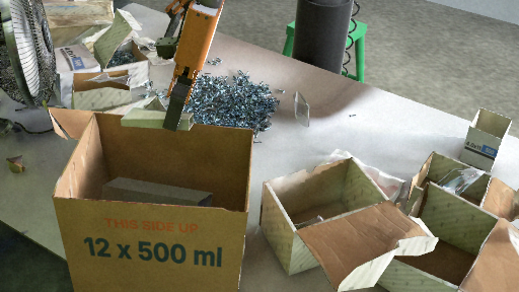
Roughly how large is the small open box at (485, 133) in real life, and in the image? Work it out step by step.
Physical size: about 13.3 cm
Opposite edges: (474, 166), (494, 112)
Size in pixels = sqrt((494 - 474)^2 + (166 - 112)^2) = 58 px
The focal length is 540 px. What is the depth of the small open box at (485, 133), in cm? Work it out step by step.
Depth = focal length * physical size / size in pixels = 540 * 13.3 / 58 = 123.8 cm
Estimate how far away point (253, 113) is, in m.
1.31
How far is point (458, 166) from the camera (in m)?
1.12
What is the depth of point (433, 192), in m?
0.99
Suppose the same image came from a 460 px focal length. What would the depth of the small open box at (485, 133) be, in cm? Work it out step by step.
Depth = focal length * physical size / size in pixels = 460 * 13.3 / 58 = 105.5 cm
